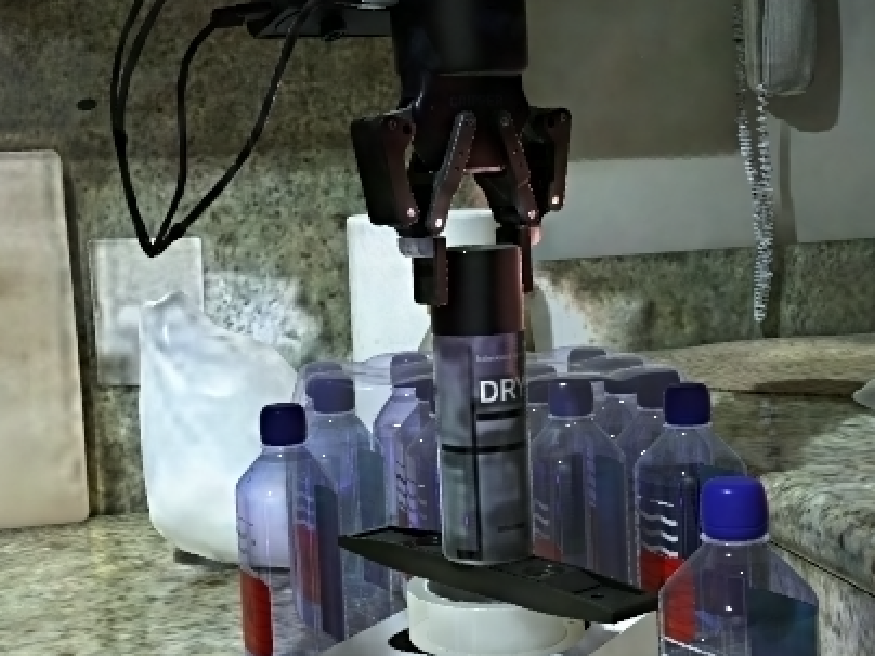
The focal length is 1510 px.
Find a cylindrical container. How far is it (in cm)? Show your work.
Position in the image: (466, 462)
Endpoints: (478, 336), (489, 564)
Span in pixels = sqrt((489 - 478)^2 + (564 - 336)^2) = 228 px
True span ≈ 12.5 cm
Depth = focal length * true span / span in pixels = 1510 * 12.5 / 228 = 82.8 cm
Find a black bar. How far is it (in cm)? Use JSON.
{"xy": [401, 542], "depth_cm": 88.8}
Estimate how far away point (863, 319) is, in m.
1.644
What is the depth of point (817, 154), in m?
1.656
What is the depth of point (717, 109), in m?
1.631
